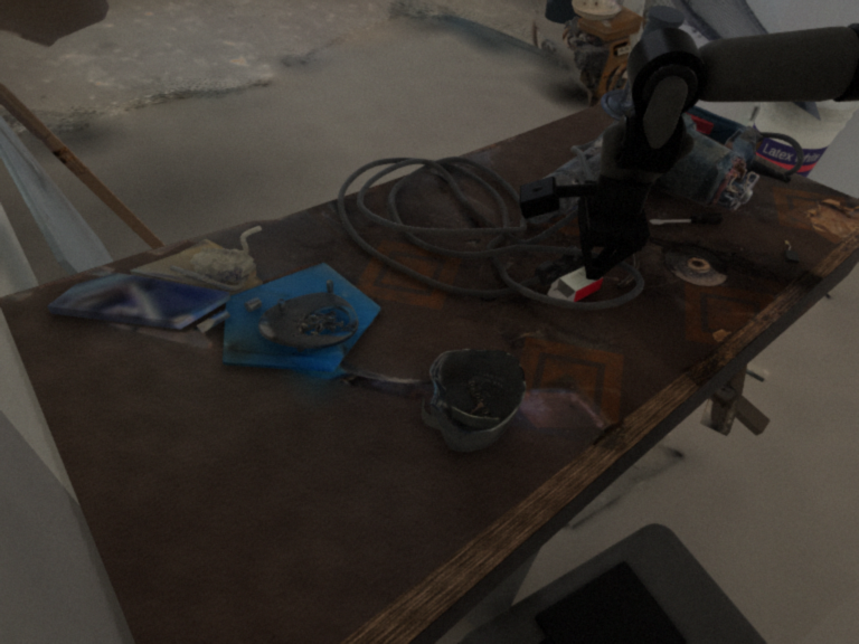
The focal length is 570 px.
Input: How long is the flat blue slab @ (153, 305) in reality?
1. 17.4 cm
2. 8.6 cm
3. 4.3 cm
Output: 1
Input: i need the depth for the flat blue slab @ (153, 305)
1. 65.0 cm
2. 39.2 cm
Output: 1
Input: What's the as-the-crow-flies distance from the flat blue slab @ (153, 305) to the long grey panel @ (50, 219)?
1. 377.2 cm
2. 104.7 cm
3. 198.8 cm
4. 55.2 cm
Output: 4
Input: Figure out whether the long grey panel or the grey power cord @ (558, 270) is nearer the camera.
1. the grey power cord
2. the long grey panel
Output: 1
